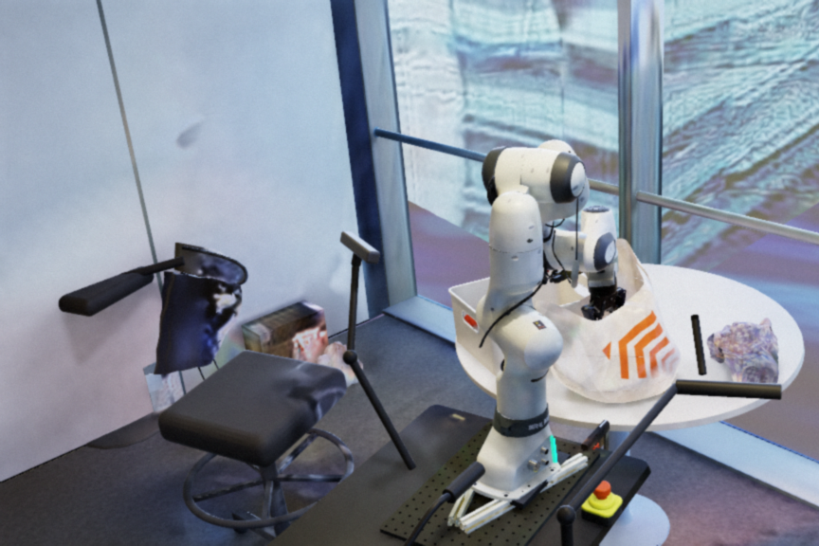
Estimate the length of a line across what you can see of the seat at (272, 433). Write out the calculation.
True size ≈ 57.8 cm
Opposite edges: (184, 501), (345, 378)
Size in the image = √((345 - 184)² + (501 - 378)²) = 203 px
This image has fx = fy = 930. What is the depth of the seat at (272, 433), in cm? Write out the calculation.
Distance from the camera = focal length × true size / size in the image = 930 × 57.8 / 203 = 264.8 cm
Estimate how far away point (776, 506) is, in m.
3.103
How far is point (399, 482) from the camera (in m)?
2.119
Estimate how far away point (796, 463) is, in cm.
328.1
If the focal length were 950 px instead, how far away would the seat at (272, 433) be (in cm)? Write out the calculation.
Distance from the camera = focal length × true size / size in the image = 950 × 57.8 / 203 = 270.5 cm
